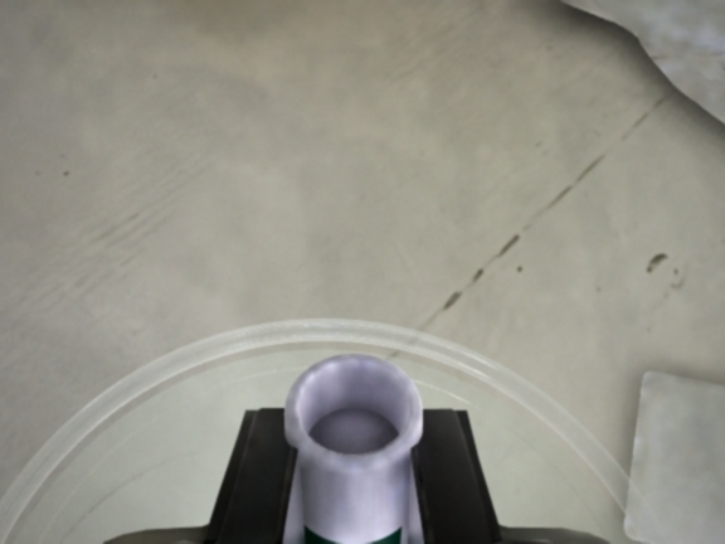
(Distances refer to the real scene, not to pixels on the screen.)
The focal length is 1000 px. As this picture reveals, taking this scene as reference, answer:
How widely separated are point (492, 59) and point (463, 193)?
41 mm

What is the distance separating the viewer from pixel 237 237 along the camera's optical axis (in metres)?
0.260

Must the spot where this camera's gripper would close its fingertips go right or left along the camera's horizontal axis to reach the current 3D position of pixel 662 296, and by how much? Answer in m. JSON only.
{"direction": "right", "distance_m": 0.077}

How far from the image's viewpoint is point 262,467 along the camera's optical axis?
0.339 ft

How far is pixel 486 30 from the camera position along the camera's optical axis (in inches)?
11.04

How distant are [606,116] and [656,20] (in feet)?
0.102

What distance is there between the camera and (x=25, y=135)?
271 millimetres

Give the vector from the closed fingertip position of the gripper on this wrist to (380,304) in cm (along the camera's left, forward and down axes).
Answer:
(-0.6, 13.0, -1.9)

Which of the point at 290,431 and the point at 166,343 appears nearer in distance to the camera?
the point at 290,431

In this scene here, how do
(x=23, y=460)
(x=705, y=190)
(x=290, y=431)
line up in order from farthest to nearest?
(x=705, y=190)
(x=23, y=460)
(x=290, y=431)

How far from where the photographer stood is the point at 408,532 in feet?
0.398

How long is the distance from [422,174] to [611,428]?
0.081 metres

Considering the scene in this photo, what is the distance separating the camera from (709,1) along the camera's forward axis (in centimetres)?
27.9

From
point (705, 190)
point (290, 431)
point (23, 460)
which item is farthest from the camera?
point (705, 190)

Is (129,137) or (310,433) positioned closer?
(310,433)

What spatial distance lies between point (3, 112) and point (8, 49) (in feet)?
0.065

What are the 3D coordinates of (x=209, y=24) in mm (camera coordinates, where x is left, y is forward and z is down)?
(43, 282, -70)

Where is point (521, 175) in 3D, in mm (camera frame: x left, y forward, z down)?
(-42, 265, -25)

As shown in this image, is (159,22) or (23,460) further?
(159,22)

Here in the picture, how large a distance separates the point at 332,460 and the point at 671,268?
0.173 meters

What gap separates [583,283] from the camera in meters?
0.255

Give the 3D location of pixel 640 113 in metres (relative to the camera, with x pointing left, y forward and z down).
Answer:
(-0.075, 0.271, -0.043)

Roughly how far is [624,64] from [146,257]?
0.140 metres

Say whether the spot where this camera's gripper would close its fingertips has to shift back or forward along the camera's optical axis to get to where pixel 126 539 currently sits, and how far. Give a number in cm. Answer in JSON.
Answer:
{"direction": "back", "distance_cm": 3.0}

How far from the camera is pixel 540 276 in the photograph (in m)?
0.256

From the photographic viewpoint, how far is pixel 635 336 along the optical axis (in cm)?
25.0

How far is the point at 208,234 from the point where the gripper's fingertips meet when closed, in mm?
147
